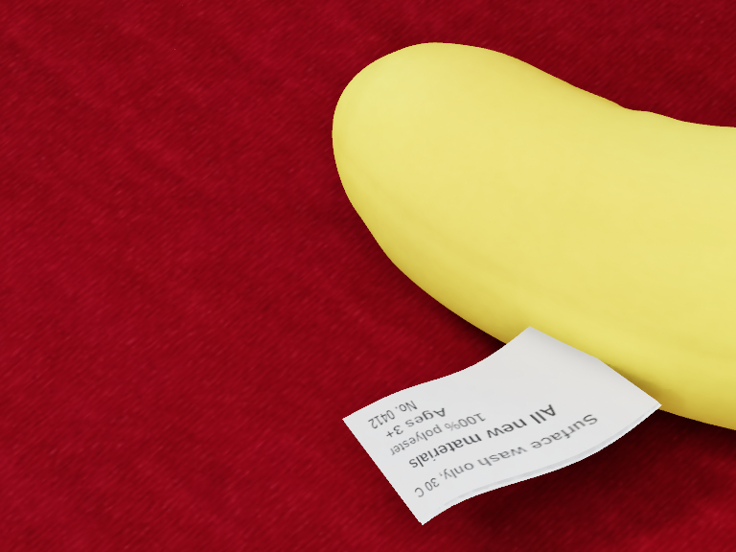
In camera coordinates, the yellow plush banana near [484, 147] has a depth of 20 inches.
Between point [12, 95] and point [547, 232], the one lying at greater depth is point [12, 95].
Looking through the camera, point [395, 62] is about 21 inches away.
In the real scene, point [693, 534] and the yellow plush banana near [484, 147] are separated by 3 inches, point to point.
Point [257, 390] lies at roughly 21 inches from the camera.
